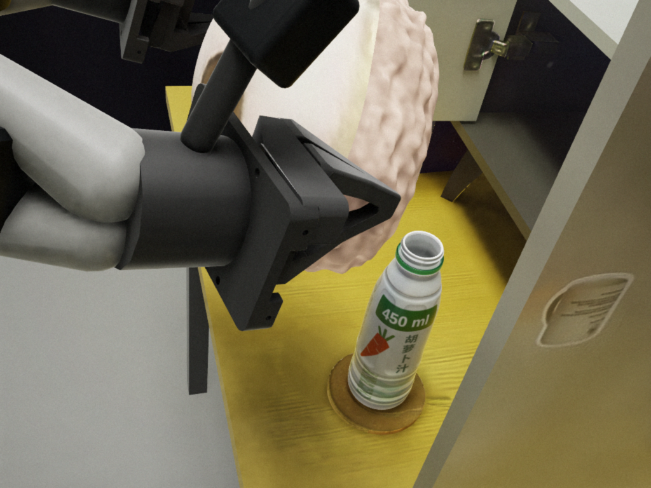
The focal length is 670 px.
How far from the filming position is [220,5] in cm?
25.4

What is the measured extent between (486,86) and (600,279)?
563 millimetres

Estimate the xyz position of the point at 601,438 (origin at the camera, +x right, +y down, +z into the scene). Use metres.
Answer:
(0.163, 0.115, 0.399)

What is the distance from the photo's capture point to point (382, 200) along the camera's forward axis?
338mm

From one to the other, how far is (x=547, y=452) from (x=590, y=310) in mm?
135

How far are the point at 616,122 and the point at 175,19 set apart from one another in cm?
32.6

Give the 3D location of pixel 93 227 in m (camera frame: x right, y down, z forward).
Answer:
(-0.087, -0.006, 0.252)

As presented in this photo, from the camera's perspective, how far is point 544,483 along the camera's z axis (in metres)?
0.43

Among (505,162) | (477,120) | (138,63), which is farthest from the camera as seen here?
(138,63)

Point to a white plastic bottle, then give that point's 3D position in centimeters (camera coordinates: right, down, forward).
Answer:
[401,309], at (6.3, 5.4, 56.3)

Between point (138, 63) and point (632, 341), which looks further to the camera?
point (138, 63)

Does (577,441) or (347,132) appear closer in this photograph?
(347,132)

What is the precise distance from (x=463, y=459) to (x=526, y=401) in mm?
55

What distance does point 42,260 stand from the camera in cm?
26.3

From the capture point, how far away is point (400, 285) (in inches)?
21.89

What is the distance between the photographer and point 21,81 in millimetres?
236

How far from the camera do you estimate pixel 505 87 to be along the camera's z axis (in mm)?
842

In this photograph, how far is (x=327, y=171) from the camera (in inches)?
11.16
